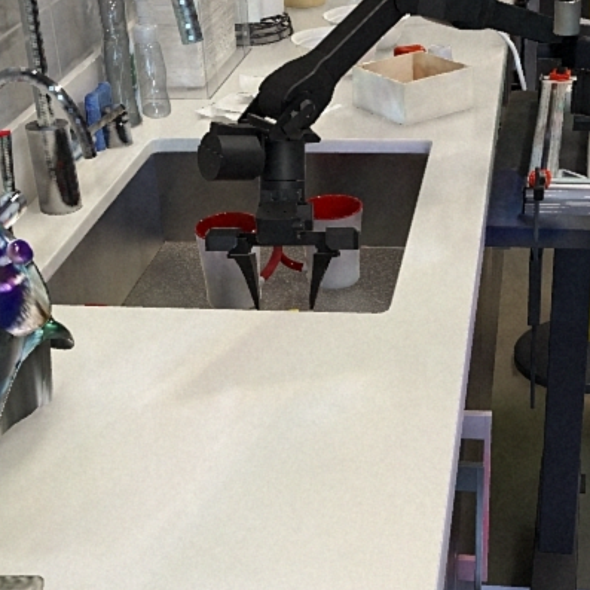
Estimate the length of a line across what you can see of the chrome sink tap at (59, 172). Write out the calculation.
Actual size ≈ 11.1 cm
Edge pixels: (50, 126), (67, 213)
Size in pixels = √((67 - 50)² + (213 - 126)²) = 89 px
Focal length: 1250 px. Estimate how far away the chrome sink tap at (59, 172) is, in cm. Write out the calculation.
Depth = focal length × actual size / size in pixels = 1250 × 11.1 / 89 = 155.9 cm
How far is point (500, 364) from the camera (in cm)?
298.1
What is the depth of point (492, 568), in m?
2.31
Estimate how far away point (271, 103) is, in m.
1.47
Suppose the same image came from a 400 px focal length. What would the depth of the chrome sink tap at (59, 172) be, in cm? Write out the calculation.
Depth = focal length × actual size / size in pixels = 400 × 11.1 / 89 = 49.9 cm
